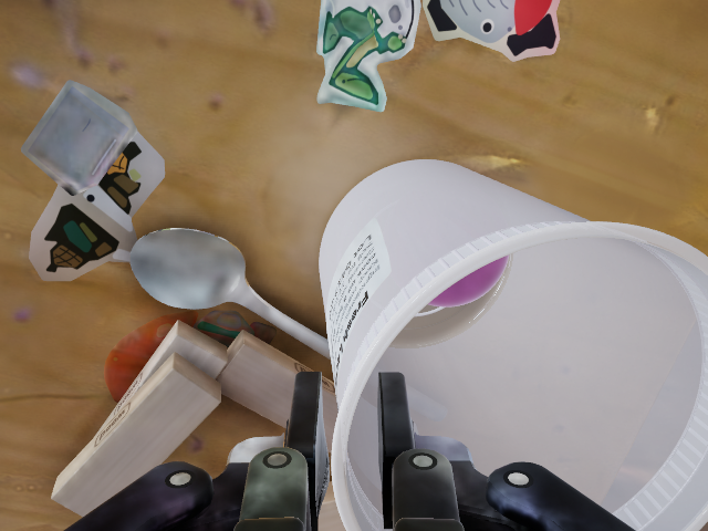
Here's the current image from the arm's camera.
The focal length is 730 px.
Operator: What's the camera's distance to the spoon near (211, 279)?
Robot: 29.9 cm from the camera.
Operator: Find out if the spot at pixel (489, 14) is farther than 50 cm from the camera
Robot: no
Operator: Give me the range from the camera to the wooden block near (165, 417).
Robot: The camera is 28.7 cm from the wooden block near (165, 417).
